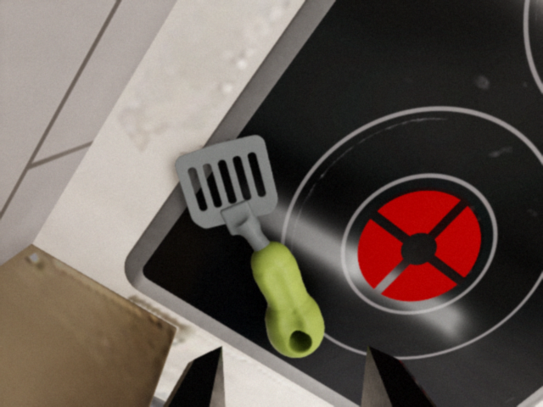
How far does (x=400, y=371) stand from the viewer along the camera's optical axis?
0.09 m

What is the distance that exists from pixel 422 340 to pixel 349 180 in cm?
8.3

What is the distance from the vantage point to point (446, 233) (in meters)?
0.14

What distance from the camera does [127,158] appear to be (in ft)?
0.44

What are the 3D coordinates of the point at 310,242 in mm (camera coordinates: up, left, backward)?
(-16, -16, -144)

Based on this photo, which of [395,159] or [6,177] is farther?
[395,159]

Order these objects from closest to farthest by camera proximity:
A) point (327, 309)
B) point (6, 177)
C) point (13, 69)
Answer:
point (13, 69) → point (6, 177) → point (327, 309)

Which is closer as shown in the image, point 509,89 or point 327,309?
point 509,89

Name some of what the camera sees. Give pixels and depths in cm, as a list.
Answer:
- spatula [303,315]: 13.3 cm

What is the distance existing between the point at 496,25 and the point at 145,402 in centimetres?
17.2

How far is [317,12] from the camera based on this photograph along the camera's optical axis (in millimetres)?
116

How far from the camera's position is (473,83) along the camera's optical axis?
12.5 centimetres

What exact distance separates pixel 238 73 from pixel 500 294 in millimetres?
140

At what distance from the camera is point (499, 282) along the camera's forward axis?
151 millimetres

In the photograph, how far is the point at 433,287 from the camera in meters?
0.15

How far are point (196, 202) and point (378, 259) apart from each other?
0.08 metres

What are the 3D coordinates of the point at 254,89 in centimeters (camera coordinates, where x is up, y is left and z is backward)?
(3.9, 0.6, -12.4)

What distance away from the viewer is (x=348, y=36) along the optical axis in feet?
0.39
